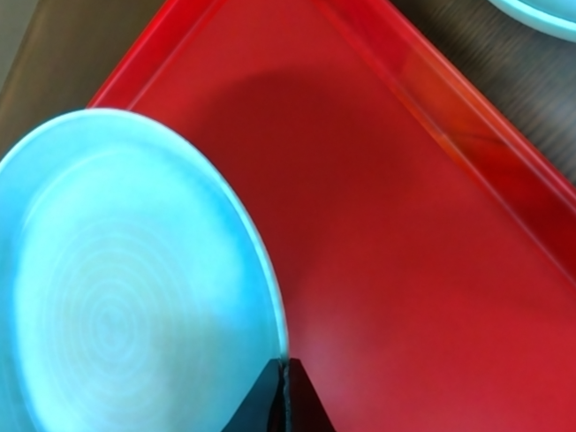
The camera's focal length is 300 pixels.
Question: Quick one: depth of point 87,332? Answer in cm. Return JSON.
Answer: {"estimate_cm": 13.6}

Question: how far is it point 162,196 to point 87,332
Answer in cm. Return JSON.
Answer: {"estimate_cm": 7.7}

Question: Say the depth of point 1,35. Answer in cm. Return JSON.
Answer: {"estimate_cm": 26.2}

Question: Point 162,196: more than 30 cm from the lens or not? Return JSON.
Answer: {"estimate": false}

